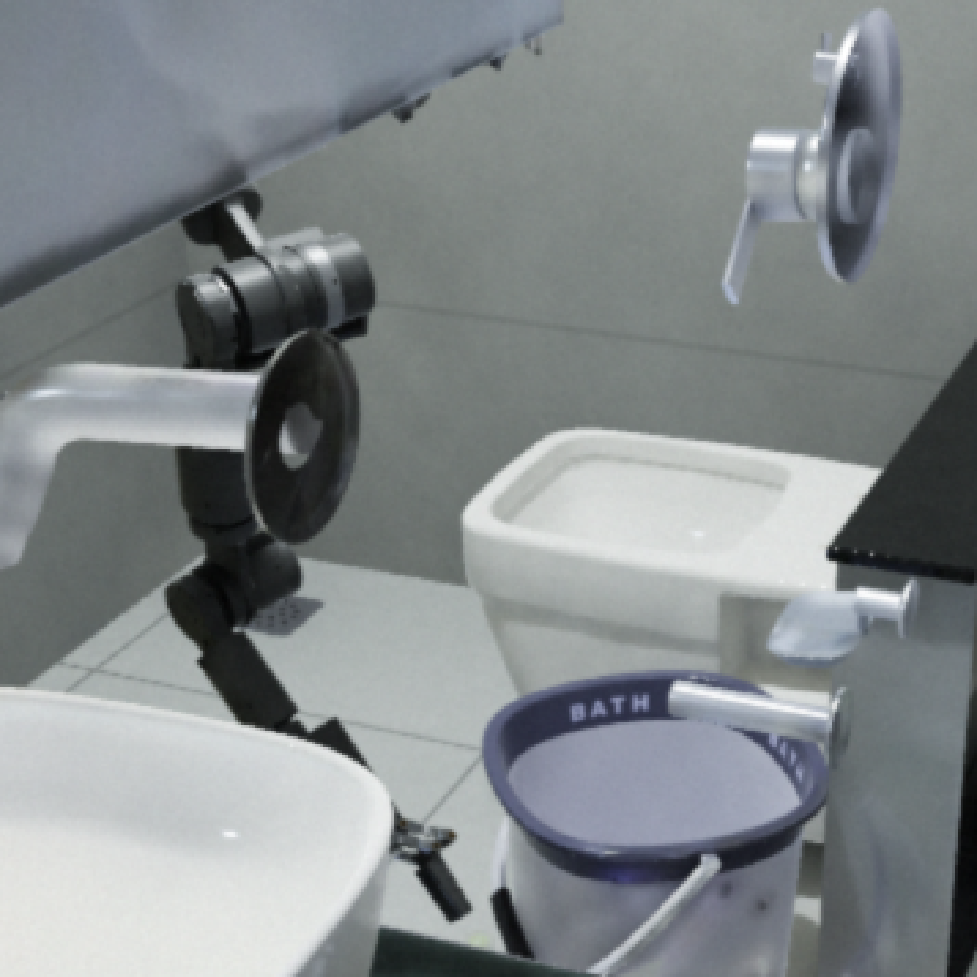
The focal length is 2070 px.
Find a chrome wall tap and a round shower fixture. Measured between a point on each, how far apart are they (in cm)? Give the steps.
Chrome wall tap: at (15, 485), depth ≈ 72.0 cm
Round shower fixture: at (866, 75), depth ≈ 130.8 cm
Difference across the image ≈ 44.8 cm
Depth difference = 130.8 − 72.0 = 58.8 cm
Straight-line distance = √(difference across the image² + depth difference²) = √(44.8² + 58.8²) = 73.9 cm
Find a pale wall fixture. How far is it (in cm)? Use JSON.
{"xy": [841, 630], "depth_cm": 170.1}
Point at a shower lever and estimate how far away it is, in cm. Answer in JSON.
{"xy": [764, 187], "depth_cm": 130.6}
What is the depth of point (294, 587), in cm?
175.4
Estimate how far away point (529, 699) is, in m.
2.154
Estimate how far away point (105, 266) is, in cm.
284.4
